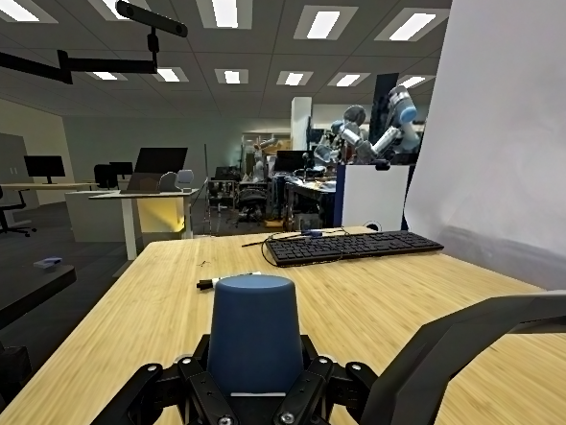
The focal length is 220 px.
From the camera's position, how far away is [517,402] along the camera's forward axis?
0.706 ft

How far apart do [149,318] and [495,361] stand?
17.15 inches

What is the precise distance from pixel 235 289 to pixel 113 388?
19.7cm

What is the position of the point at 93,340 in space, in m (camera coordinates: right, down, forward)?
(-0.250, 0.173, 0.239)

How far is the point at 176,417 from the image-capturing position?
164 millimetres

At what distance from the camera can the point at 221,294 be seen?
0.14 m

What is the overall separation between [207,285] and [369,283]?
0.998 ft

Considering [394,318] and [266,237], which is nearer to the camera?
[394,318]

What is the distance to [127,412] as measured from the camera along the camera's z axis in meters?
0.08

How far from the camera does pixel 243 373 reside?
4.75 inches

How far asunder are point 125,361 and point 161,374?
6.72 inches

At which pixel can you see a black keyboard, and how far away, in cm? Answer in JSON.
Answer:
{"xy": [388, 247], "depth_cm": 59.0}

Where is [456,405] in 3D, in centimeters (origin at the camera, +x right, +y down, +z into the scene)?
(15.4, 18.1, 20.6)

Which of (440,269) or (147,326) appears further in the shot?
(440,269)

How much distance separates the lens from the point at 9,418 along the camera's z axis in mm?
145

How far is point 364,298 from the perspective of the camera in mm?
375

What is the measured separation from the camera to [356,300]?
367 mm
